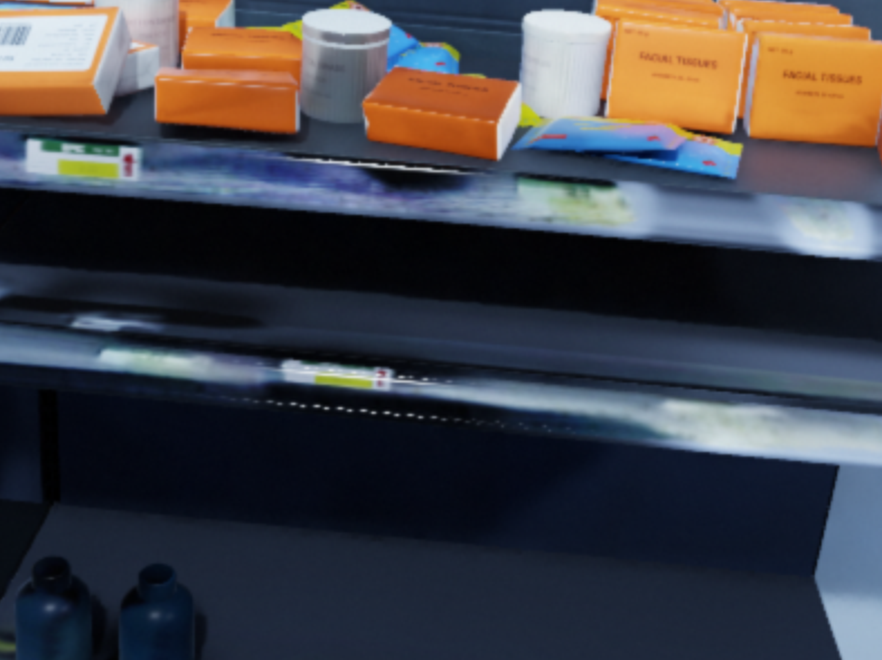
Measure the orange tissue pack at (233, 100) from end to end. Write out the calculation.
Real span: about 11.0 cm
Edges: (154, 97), (299, 103)
Apparent span = sqrt((299 - 154)^2 + (103 - 97)^2) = 145 px
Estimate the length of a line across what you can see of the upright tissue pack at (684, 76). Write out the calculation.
Real span: about 11.0 cm
Edges: (611, 67), (740, 84)
Apparent span = sqrt((740 - 611)^2 + (84 - 67)^2) = 130 px
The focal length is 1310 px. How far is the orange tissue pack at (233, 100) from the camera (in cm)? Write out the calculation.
Depth = focal length * real span / apparent span = 1310 * 11.0 / 145 = 99.4 cm
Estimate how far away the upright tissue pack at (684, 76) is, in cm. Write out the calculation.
Depth = focal length * real span / apparent span = 1310 * 11.0 / 130 = 110.8 cm
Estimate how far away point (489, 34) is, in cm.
129.4
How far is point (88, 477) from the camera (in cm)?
151.5
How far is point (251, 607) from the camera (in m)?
1.392
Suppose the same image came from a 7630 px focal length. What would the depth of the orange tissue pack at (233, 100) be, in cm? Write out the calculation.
Depth = focal length * real span / apparent span = 7630 * 11.0 / 145 = 578.8 cm
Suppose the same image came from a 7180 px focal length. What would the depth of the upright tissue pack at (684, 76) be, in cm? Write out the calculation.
Depth = focal length * real span / apparent span = 7180 * 11.0 / 130 = 607.5 cm
